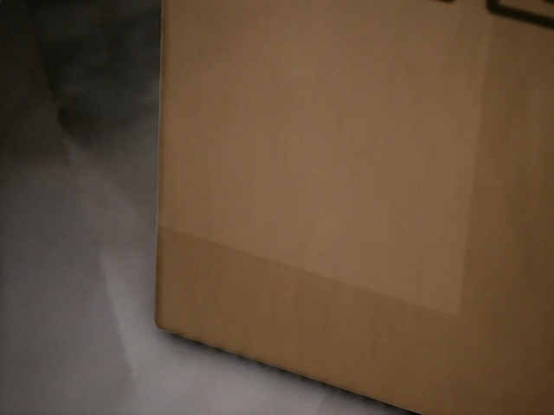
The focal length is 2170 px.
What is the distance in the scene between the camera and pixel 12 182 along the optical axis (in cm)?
71.1

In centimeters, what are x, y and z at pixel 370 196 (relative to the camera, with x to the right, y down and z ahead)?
(2.5, -0.3, 58.1)

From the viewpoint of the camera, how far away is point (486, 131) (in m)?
0.55

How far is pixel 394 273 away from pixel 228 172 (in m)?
0.05

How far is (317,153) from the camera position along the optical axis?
0.58m

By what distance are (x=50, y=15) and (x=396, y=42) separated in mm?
255

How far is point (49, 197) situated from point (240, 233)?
11.3 centimetres

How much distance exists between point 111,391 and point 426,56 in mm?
159

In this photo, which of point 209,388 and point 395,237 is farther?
point 209,388

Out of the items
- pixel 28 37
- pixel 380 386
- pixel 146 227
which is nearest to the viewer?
pixel 380 386

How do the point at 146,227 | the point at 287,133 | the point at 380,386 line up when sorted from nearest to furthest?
the point at 287,133
the point at 380,386
the point at 146,227

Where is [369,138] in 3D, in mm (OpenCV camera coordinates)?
(24, -18, 569)

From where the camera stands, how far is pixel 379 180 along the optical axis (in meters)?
0.58

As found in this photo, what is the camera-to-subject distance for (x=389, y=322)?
23.85 inches

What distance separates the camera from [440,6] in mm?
533

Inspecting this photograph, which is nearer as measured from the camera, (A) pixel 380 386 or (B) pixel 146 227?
(A) pixel 380 386

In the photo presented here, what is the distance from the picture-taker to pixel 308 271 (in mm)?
608

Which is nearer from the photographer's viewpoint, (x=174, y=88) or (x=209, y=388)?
(x=174, y=88)

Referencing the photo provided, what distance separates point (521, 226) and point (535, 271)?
0.01 metres

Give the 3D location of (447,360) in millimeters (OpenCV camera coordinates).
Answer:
(47, 43, 604)

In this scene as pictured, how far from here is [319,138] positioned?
57.7 centimetres

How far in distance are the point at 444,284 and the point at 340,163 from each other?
44mm

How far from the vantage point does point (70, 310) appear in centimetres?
66.7
